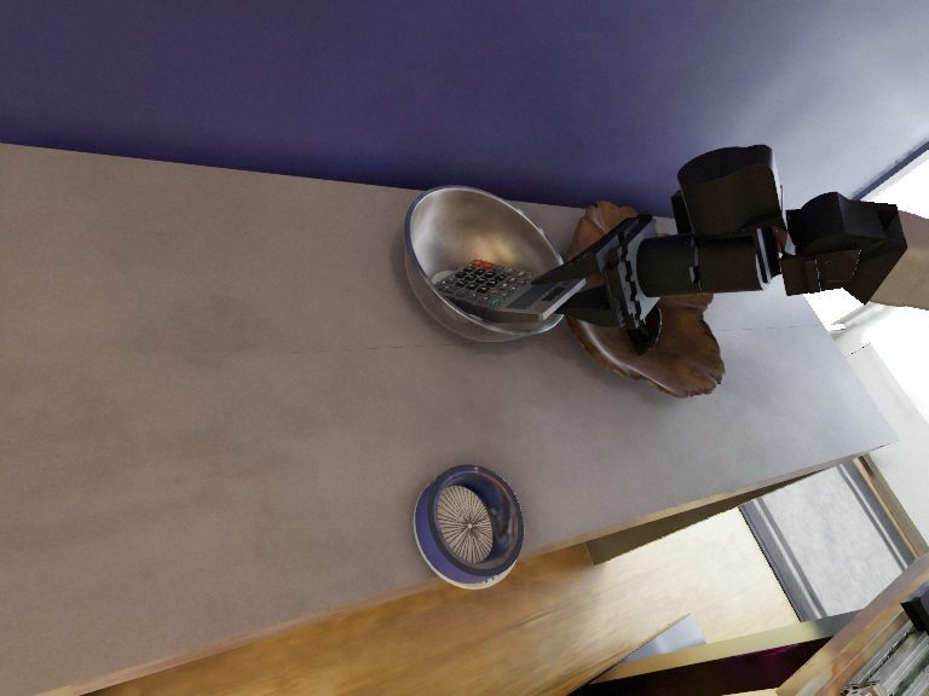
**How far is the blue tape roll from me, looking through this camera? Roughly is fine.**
about 0.54 metres

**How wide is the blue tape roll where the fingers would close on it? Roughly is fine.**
about 0.10 metres

